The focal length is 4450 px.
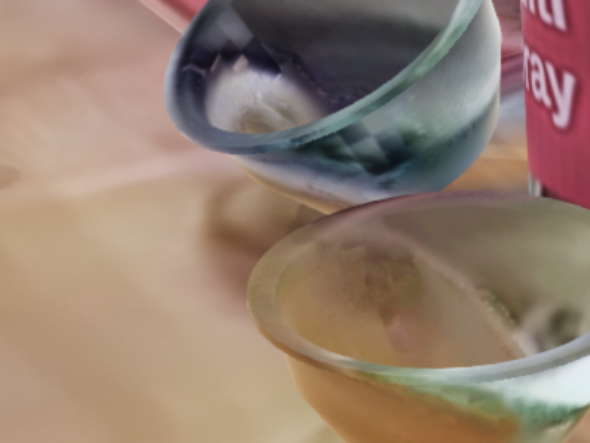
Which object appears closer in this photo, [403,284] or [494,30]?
[403,284]

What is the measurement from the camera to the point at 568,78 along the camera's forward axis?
932 mm

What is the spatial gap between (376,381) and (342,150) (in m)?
0.120

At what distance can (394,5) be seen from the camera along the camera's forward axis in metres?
1.013

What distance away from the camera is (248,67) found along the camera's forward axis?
1.009 metres

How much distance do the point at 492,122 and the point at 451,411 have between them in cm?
14.4

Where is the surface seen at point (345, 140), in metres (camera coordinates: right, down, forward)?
(0.011, -0.017, 0.955)

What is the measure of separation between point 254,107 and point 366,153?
5.6cm

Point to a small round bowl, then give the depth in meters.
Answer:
(440,283), 0.914 meters

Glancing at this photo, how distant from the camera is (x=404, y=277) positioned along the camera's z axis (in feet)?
2.994

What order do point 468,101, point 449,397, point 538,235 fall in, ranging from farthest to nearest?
point 468,101
point 538,235
point 449,397

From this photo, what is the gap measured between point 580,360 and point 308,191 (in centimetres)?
12.9

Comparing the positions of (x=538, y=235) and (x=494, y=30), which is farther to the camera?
(x=494, y=30)

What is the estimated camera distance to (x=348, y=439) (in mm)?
873

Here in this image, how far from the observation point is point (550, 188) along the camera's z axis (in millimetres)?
949

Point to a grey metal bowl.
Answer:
[367,37]

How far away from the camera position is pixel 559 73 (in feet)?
3.063

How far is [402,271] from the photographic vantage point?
91.2 centimetres

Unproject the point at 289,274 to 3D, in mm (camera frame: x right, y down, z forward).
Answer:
(-1, 11, 892)
